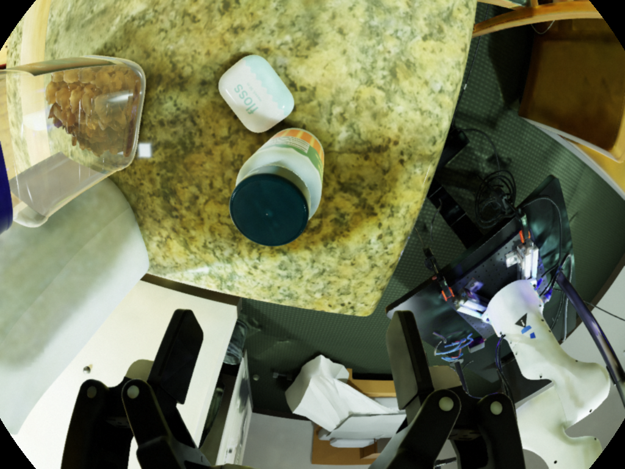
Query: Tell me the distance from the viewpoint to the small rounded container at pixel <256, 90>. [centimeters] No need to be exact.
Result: 16 cm
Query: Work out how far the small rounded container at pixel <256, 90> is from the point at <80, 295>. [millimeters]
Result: 243 mm
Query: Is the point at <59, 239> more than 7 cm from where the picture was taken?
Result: yes
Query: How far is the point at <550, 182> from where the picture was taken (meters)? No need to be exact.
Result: 0.39 m
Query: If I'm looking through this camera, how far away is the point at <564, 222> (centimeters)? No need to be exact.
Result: 44 cm
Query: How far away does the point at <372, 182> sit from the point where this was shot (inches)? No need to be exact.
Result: 8 in
